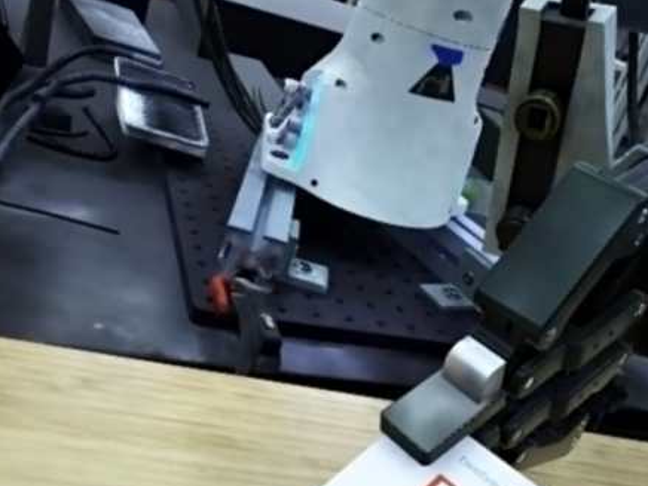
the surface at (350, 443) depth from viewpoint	358 mm
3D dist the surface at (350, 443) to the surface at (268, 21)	910 mm
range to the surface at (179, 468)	311 mm
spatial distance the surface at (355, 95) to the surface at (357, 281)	142 mm
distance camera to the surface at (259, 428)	349 mm
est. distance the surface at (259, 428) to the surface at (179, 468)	49 mm
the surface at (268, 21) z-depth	1161 mm
